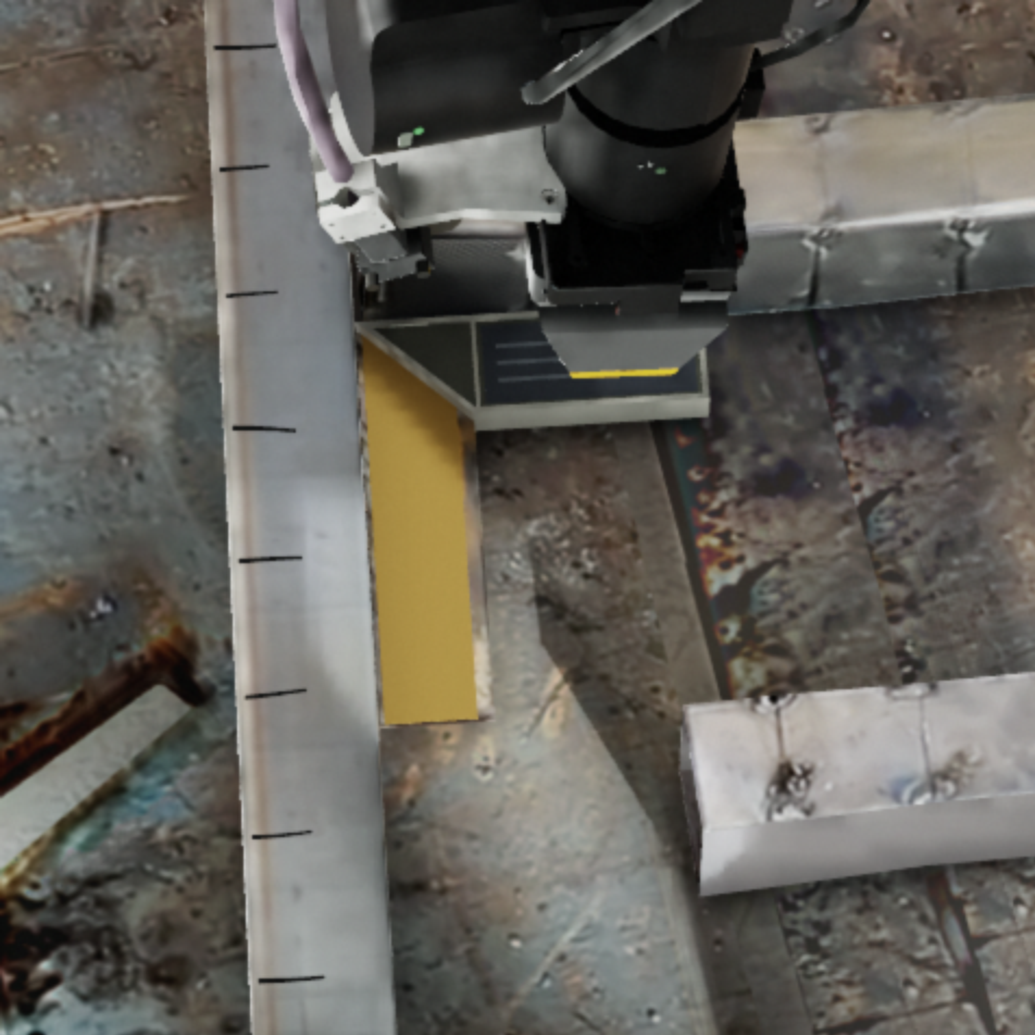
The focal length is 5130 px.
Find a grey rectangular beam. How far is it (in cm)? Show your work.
Position in the image: (312, 655)
Endpoints: (228, 526), (365, 518)
Apparent size = sqrt((365 - 228)^2 + (526 - 518)^2) = 137 px
Actual size: about 4.7 cm
Depth = focal length * actual size / apparent size = 5130 * 4.7 / 137 = 176.0 cm
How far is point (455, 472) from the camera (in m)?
1.829
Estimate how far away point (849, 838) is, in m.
1.745
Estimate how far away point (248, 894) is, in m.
1.712
